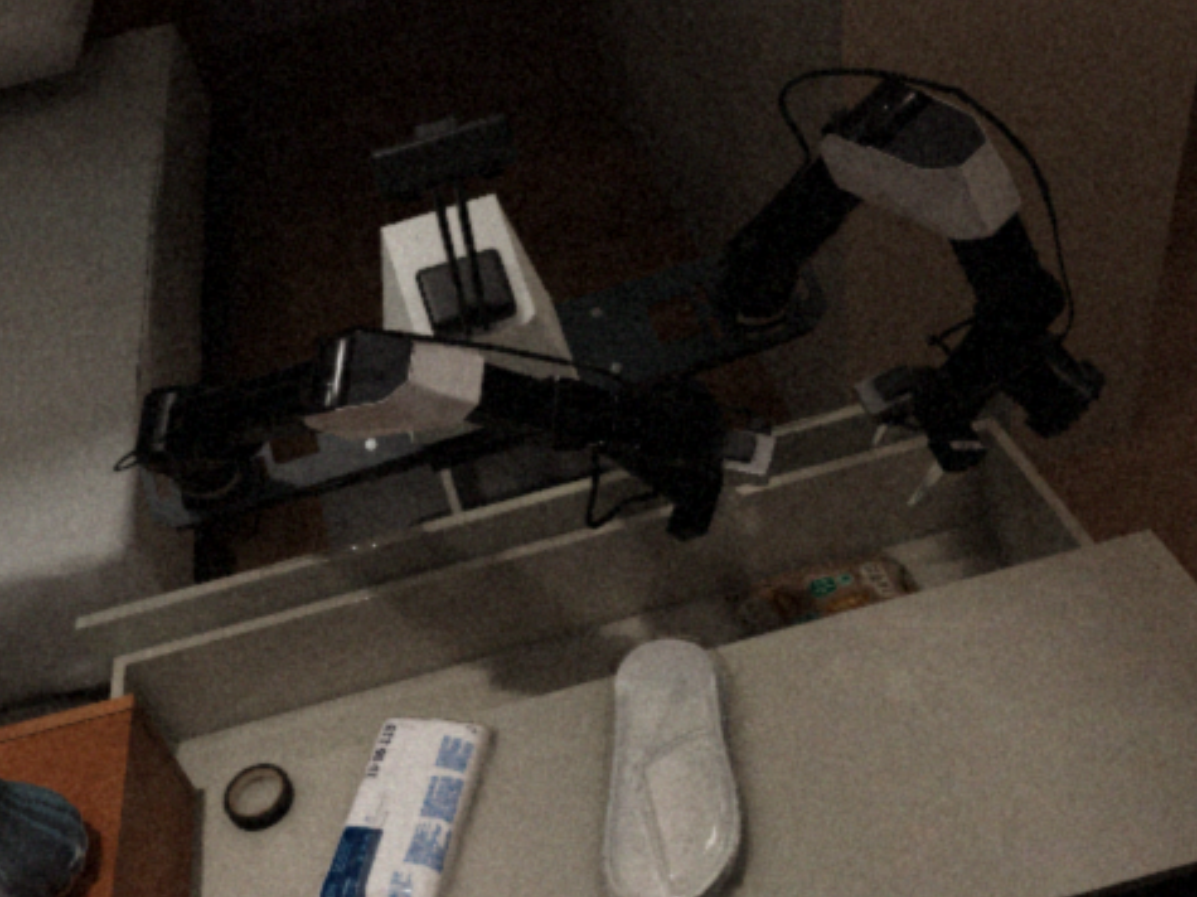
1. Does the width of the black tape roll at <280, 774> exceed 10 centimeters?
no
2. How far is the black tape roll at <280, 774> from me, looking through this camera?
112.5 centimeters
